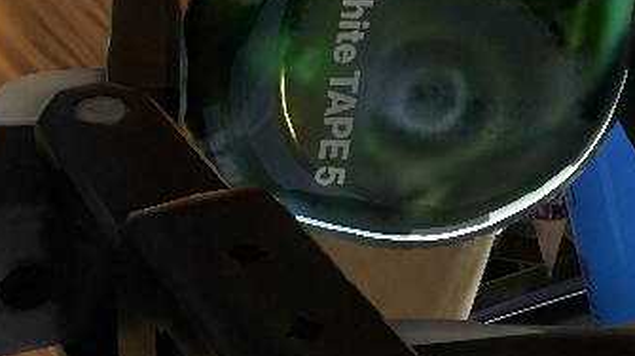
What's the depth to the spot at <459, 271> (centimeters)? The camera is 24.3 centimeters from the spot at <459, 271>.
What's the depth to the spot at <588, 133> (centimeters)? The camera is 16.3 centimeters from the spot at <588, 133>.
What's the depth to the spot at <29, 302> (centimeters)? The camera is 12.2 centimeters from the spot at <29, 302>.
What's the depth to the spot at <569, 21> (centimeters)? The camera is 15.5 centimeters from the spot at <569, 21>.
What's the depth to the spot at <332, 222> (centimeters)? The camera is 16.4 centimeters from the spot at <332, 222>.
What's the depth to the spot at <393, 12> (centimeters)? The camera is 15.1 centimeters from the spot at <393, 12>.
